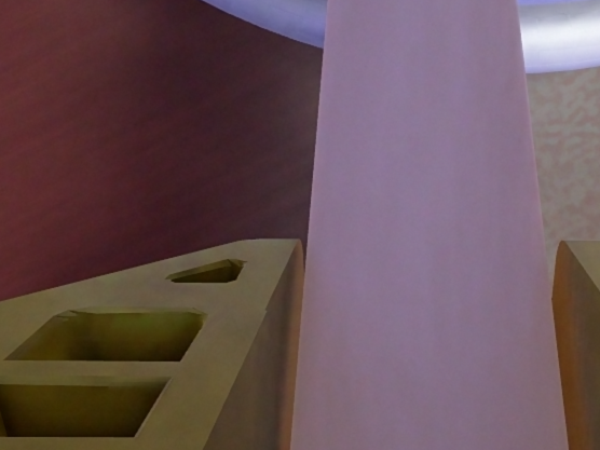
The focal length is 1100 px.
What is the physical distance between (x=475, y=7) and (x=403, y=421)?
0.04 meters

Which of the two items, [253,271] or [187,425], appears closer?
[187,425]

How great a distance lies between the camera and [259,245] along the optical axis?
9.7 cm

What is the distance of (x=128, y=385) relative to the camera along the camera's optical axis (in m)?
0.07

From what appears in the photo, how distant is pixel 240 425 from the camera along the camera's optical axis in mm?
71

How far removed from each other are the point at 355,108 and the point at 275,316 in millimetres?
20

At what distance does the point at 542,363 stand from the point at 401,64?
2.8 centimetres

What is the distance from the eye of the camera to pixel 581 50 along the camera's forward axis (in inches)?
7.56

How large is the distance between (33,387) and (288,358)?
3.0cm

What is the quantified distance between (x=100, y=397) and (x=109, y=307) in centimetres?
1.3

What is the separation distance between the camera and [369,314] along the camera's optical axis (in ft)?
0.28

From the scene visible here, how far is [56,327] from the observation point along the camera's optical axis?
80 mm

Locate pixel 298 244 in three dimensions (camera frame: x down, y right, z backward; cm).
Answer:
(0.2, 0.0, -9.9)

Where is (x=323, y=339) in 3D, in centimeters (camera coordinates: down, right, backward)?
(0.9, 0.2, -8.8)

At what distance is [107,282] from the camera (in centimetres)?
8.8

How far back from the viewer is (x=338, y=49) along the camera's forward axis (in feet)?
0.33

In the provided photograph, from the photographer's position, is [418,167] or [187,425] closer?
[187,425]

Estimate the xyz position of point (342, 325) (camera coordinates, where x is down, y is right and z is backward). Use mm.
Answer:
(8, 3, -87)

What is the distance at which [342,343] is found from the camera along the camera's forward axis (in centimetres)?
8.6
